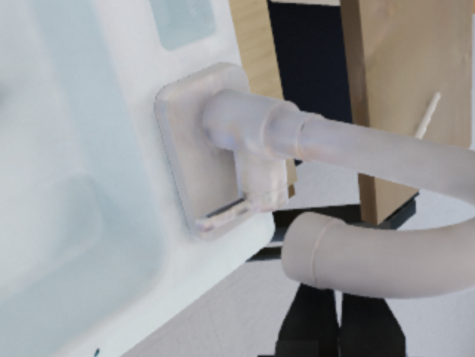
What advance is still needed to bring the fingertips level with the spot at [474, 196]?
2.6 cm
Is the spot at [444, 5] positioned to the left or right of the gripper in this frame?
right
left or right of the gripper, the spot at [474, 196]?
right
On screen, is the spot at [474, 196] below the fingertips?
no
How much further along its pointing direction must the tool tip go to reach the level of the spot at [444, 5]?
31.3 cm
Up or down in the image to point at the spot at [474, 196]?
up
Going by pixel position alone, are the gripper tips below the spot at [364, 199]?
yes
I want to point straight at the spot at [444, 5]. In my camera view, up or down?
up
